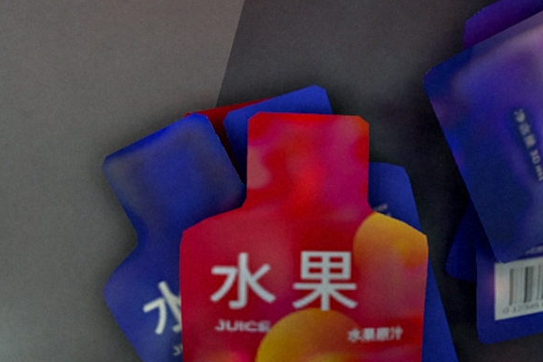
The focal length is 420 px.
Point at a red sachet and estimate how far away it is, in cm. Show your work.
Position in the image: (256, 350)
Endpoints: (181, 313), (423, 313)
Span in the image = 423 - 181 = 242 px
Real span ~ 6.5 cm
Depth = focal length * real span / span in the image = 420 * 6.5 / 242 = 11.3 cm
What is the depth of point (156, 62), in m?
0.124
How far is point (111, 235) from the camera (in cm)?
12.8
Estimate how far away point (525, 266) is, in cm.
14.4
